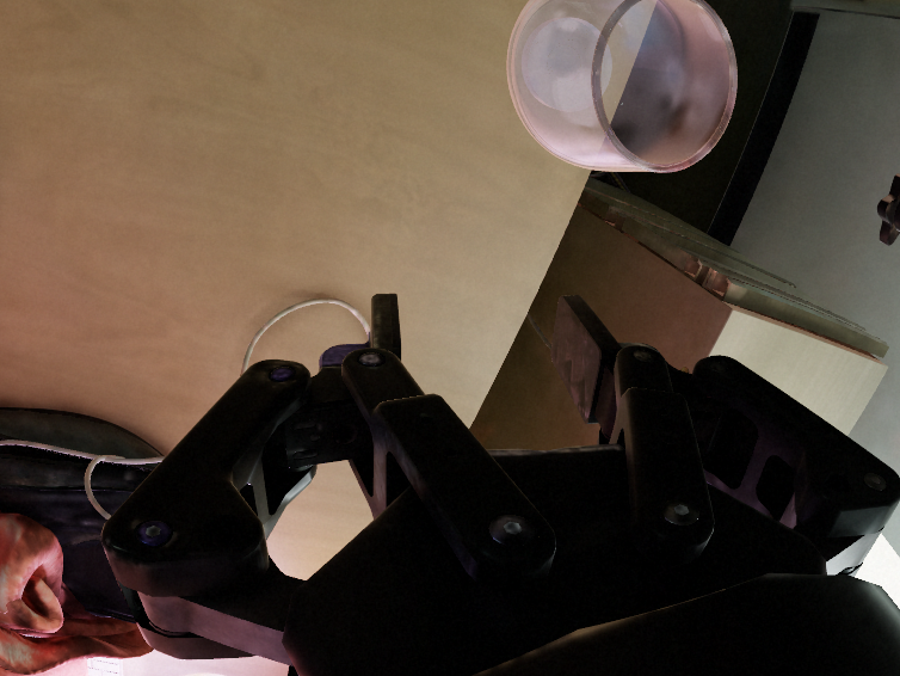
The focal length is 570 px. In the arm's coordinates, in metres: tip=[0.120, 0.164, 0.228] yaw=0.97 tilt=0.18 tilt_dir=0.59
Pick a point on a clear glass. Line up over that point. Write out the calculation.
Clear glass: at (651, 80)
Going straight down, the gripper lands at: (385, 185)
Offset right in the picture: about 0.141 m
Offset up in the picture: about 0.066 m
Picture right, in the arm's axes = (cos(yaw), sin(yaw)) = (cos(0.97), sin(0.97)) = (0.565, 0.825)
Picture up, in the arm's axes = (-sin(yaw), cos(yaw)) = (-0.825, 0.565)
Move = offset right * picture right + offset up * picture up = 0.141 * (0.565, 0.825) + 0.066 * (-0.825, 0.565) = (0.025, 0.154) m
New position = tip + move = (0.120, 0.164) + (0.025, 0.154) = (0.145, 0.318) m
Distance to move = sqrt(0.025^2 + 0.154^2) = 0.156 m
Already lined up (within 0.02 m)? 0.156 >= 0.02, so no
